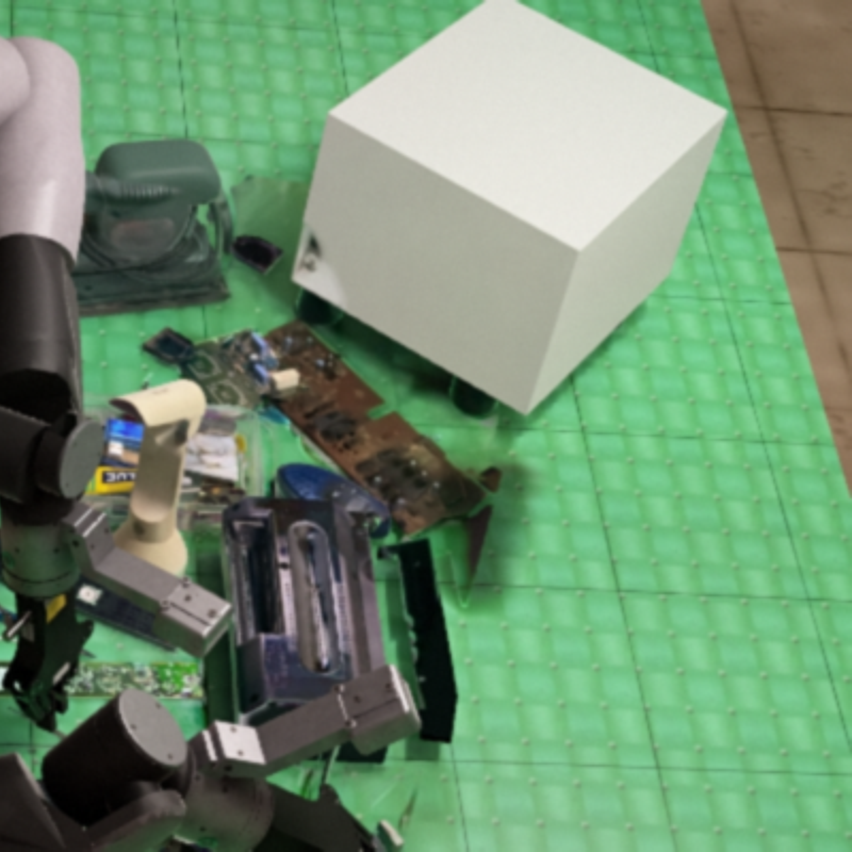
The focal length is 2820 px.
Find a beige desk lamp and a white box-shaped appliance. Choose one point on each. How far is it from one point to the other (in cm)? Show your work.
Beige desk lamp: at (171, 418), depth ≈ 216.7 cm
White box-shaped appliance: at (495, 263), depth ≈ 236.5 cm
Gap across the image ≈ 30.2 cm
Depth gap = 236.5 - 216.7 = 19.8 cm
Distance = sqrt(gap across the image^2 + depth gap^2) = sqrt(30.2^2 + 19.8^2) = 36.1 cm
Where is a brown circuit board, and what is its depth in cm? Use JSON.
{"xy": [320, 388], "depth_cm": 249.8}
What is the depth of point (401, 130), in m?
2.384
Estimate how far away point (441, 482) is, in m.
2.427
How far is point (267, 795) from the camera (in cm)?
180.8
